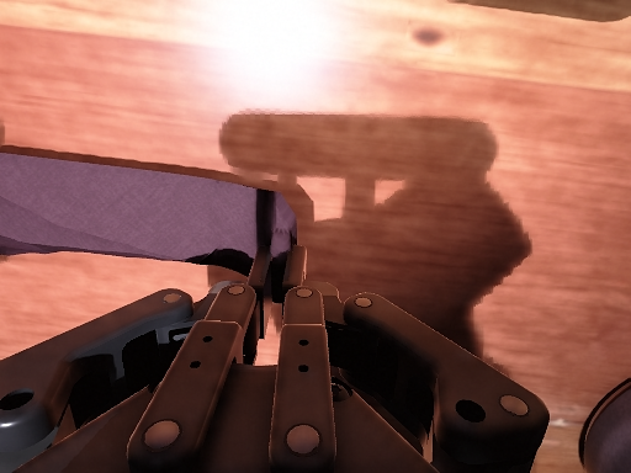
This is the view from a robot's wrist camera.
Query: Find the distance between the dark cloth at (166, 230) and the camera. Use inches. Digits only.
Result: 6.9
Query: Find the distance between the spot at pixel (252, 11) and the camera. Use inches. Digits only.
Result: 7.2
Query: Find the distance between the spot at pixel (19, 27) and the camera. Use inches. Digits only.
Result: 7.4
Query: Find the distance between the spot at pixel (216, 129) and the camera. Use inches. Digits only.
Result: 8.0
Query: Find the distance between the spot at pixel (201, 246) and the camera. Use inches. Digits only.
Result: 7.0
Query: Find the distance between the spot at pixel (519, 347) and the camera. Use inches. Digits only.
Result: 9.7
